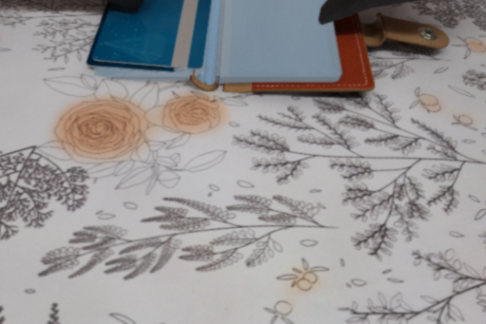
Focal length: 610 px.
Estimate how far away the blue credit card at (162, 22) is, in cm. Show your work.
Actual size ≈ 5.4 cm
Edge pixels: (106, 17), (208, 26)
Size in pixels = √((208 - 106)² + (26 - 17)²) = 102 px
Depth = focal length × actual size / size in pixels = 610 × 5.4 / 102 = 32.3 cm
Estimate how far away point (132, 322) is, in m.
0.201
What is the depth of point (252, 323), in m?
0.205
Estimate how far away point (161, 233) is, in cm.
22.9
